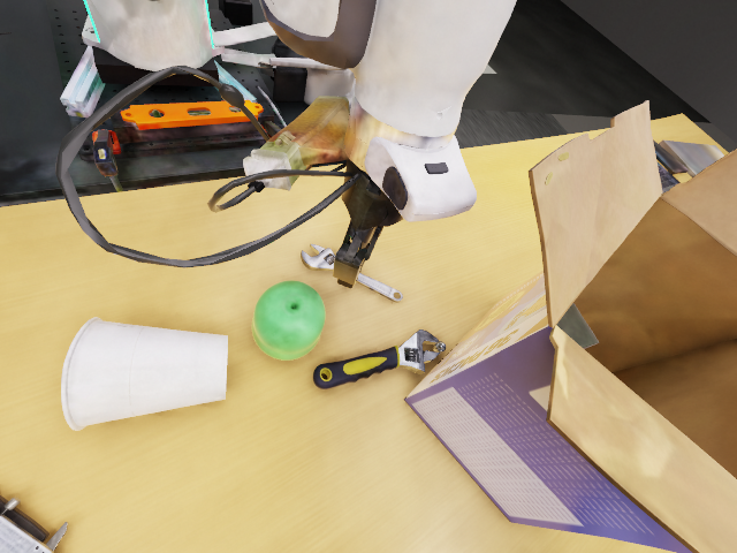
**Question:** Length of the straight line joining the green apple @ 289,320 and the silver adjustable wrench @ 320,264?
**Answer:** about 5.0 in

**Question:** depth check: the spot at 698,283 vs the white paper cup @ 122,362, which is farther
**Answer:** the spot at 698,283

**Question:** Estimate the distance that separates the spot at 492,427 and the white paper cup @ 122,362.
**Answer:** about 12.1 in

